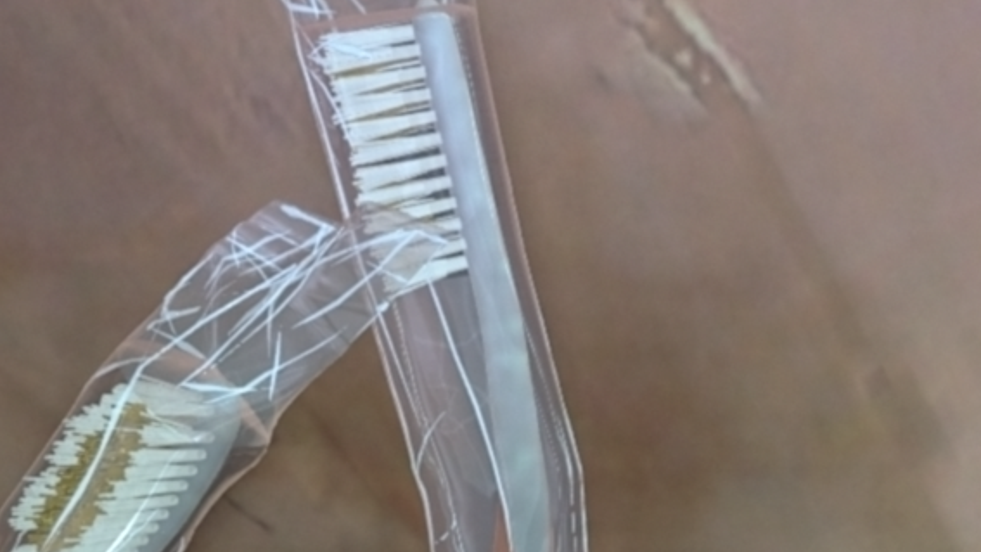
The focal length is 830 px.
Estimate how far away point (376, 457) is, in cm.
11.6
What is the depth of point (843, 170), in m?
0.107
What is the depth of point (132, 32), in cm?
10.1
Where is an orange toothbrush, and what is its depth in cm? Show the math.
Pixel: (56, 539)
Edges: (53, 436), (184, 547)
Size in the image = √((184 - 53)² + (547 - 436)²) = 172 px
Actual size ≈ 2.1 cm
Distance = focal length · actual size / size in the image = 830 · 2.1 / 172 = 10.1 cm
